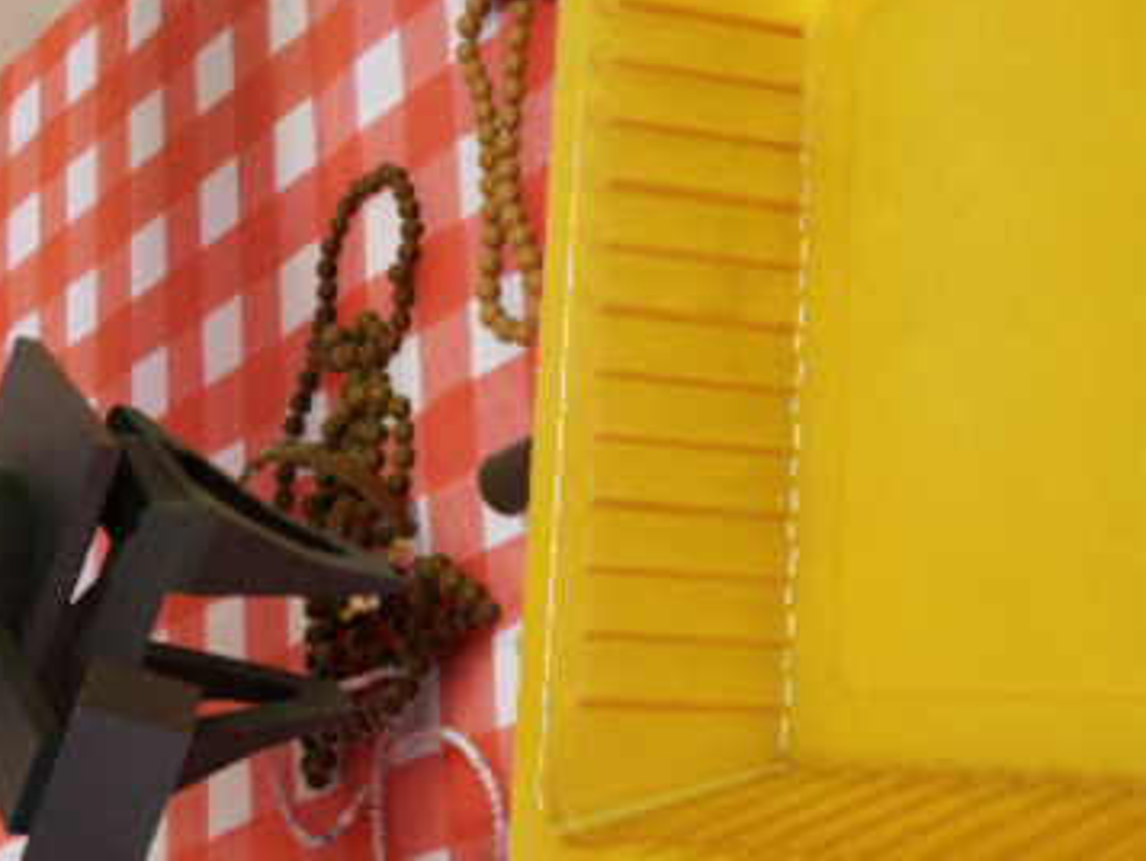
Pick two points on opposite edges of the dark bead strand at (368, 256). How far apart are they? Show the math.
Physical span ≈ 6.6 cm
Edge pixels: (353, 368), (382, 164)
Span in the image = √((382 − 353)² + (368 − 164)²) = 206 px
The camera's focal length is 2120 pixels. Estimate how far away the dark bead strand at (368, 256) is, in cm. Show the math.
Depth = focal length × physical span ÷ span in the image = 2120 × 6.6 ÷ 206 = 67.9 cm
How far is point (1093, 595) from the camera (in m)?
0.431
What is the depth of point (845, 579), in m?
0.487
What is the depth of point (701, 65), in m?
0.517
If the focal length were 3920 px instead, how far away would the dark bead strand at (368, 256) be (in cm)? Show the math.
Depth = focal length × physical span ÷ span in the image = 3920 × 6.6 ÷ 206 = 125.6 cm
